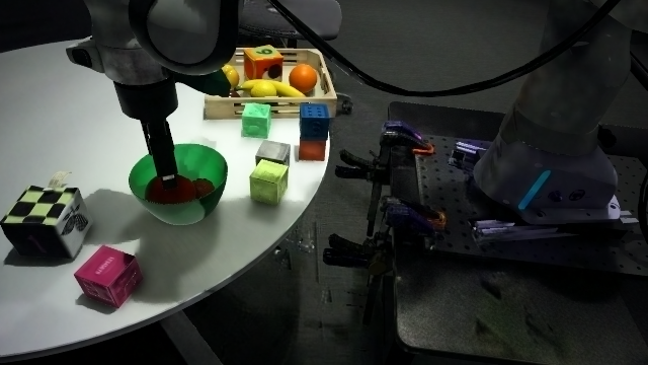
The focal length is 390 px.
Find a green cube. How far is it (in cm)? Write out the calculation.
Pixel: (256, 117)
Opposite edges: (256, 103), (256, 137)
Apparent size = 137 - 103 = 34 px
Physical size ≈ 7.6 cm
Distance = focal length * physical size / apparent size = 390 * 7.6 / 34 = 87.2 cm
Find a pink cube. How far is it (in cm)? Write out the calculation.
Pixel: (109, 277)
Opposite edges: (89, 297), (131, 255)
Apparent size = sqrt((131 - 89)^2 + (297 - 255)^2) = 59 px
Physical size ≈ 8.4 cm
Distance = focal length * physical size / apparent size = 390 * 8.4 / 59 = 55.5 cm
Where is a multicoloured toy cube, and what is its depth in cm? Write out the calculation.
Pixel: (264, 60)
Opposite edges: (244, 62), (282, 63)
Apparent size = sqrt((282 - 244)^2 + (63 - 62)^2) = 38 px
Physical size ≈ 10.1 cm
Distance = focal length * physical size / apparent size = 390 * 10.1 / 38 = 103.7 cm
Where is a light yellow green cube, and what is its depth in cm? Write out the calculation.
Pixel: (267, 176)
Opposite edges: (263, 201), (273, 162)
Apparent size = sqrt((273 - 263)^2 + (201 - 162)^2) = 40 px
Physical size ≈ 7.4 cm
Distance = focal length * physical size / apparent size = 390 * 7.4 / 40 = 72.2 cm
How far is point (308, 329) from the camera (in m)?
1.319
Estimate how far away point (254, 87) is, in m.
0.919
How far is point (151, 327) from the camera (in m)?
1.277
